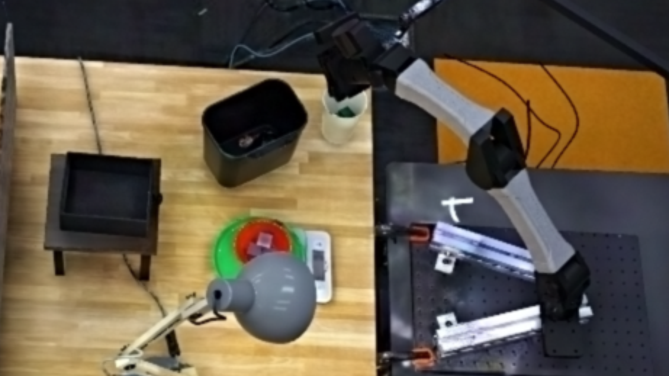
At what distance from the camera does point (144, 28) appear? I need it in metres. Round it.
4.3 m
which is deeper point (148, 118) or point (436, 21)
Point (436, 21)
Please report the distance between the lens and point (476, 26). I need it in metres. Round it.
4.4 m
